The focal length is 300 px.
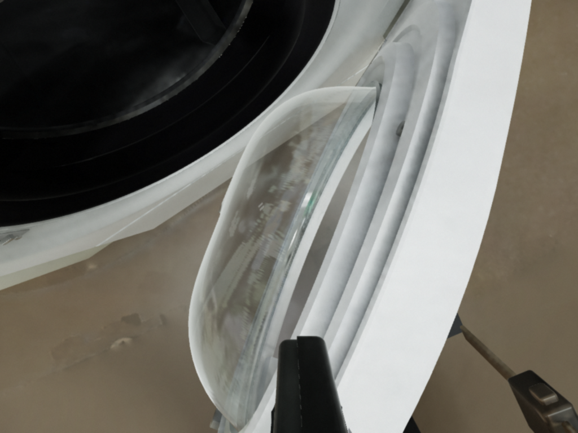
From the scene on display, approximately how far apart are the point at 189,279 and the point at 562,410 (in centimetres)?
89.9

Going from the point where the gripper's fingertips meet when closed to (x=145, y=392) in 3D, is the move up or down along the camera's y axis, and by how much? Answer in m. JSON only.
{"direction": "down", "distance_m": 0.549}

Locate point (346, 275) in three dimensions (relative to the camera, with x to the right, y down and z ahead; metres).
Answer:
(0.026, 0.027, 0.135)

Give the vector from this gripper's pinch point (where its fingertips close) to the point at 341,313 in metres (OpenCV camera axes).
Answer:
(0.019, 0.001, 0.050)

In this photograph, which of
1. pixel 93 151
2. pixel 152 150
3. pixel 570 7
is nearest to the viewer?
pixel 93 151

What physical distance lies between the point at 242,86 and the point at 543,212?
0.99 metres

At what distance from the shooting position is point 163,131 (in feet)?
1.79

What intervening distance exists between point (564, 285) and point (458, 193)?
3.884 ft

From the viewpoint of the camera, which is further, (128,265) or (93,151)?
(128,265)

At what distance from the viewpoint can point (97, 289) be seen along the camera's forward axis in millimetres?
949

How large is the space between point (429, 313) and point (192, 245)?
2.942 feet

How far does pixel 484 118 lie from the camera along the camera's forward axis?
0.419ft

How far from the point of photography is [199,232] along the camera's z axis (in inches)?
36.59

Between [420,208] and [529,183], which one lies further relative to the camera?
[529,183]

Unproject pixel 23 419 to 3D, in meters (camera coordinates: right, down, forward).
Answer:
(-0.894, 0.683, 0.996)

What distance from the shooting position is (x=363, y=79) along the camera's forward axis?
0.34 meters

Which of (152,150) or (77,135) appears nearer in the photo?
(77,135)

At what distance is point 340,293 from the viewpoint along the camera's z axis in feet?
0.44

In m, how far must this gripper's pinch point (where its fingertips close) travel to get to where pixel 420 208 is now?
0.07

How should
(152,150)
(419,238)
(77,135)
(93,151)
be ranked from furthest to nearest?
(152,150) → (93,151) → (77,135) → (419,238)

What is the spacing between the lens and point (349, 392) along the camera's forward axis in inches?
4.34

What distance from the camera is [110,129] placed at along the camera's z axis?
1.623 ft

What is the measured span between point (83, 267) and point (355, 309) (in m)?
1.08

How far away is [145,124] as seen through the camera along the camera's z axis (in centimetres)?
52.9

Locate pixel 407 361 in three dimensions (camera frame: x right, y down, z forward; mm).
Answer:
(45, 56, 113)

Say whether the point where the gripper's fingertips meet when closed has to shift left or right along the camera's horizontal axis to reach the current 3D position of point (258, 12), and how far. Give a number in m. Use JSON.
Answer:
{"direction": "left", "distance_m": 0.047}

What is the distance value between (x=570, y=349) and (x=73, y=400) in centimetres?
165.4
